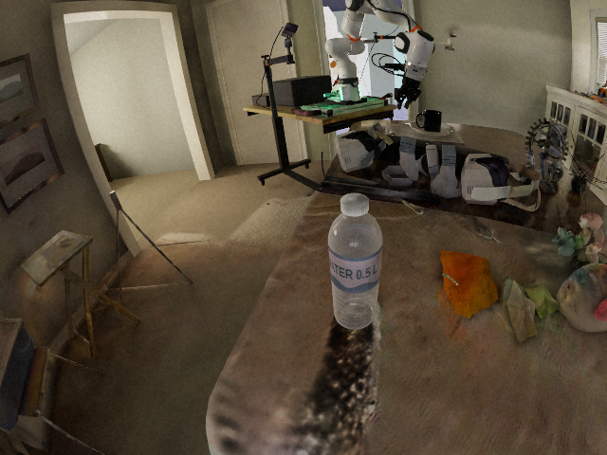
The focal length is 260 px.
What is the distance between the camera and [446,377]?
0.26 meters

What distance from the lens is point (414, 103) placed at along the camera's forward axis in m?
2.39

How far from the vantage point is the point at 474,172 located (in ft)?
1.69

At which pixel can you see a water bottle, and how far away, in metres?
[347, 232], 0.263 metres

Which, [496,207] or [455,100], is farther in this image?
[455,100]

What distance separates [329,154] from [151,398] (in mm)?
2845

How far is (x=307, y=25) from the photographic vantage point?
2141 mm

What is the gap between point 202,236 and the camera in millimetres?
2032

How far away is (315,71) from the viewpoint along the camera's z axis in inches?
96.02

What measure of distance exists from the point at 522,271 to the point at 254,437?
0.51 meters

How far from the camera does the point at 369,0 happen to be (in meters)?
0.84

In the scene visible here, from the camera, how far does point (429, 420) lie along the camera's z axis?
8.75 inches

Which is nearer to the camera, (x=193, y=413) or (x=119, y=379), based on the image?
(x=193, y=413)

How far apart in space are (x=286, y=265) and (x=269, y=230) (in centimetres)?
151.5

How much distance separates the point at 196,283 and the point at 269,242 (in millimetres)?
591

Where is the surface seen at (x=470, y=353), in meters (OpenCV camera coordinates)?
(0.228, 0.171, 0.279)

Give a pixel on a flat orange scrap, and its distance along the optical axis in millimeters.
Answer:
(468, 277), 366 millimeters

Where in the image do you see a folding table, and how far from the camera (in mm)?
[43,269], 783 mm

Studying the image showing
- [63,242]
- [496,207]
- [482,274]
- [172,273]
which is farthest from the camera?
[172,273]

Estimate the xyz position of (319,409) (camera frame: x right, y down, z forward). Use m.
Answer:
(0.019, 0.216, 0.260)
